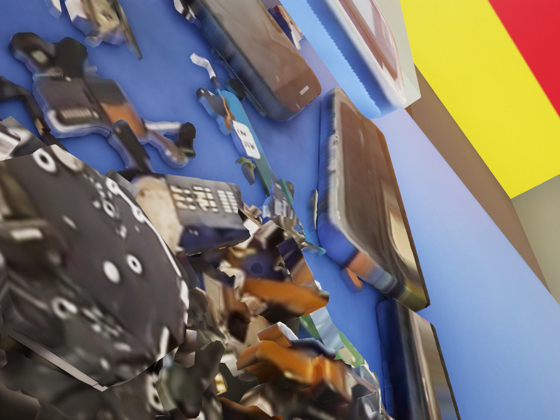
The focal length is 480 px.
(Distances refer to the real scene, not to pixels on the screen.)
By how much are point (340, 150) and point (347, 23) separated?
0.309 feet

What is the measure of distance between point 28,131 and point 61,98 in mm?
40

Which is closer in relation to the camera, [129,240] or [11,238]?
[11,238]

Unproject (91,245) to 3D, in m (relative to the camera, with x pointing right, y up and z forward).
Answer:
(-0.030, -0.006, 0.077)

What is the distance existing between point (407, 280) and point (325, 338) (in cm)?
8.1

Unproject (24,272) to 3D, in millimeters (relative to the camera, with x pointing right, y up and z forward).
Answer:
(-32, -8, 61)

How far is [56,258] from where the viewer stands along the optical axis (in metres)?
0.068

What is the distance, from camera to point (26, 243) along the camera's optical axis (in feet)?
0.210

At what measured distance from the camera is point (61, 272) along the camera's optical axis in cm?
6.7

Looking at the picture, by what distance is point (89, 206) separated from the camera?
8.3cm

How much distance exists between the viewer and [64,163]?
0.272 feet

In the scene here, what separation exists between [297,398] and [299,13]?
0.102m

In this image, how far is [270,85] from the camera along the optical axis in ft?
0.679

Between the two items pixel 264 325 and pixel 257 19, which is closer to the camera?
pixel 264 325

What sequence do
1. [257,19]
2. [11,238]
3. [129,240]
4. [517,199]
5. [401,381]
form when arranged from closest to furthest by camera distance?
[11,238], [129,240], [401,381], [257,19], [517,199]

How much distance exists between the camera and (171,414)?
0.260ft

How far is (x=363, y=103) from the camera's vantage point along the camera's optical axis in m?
0.154
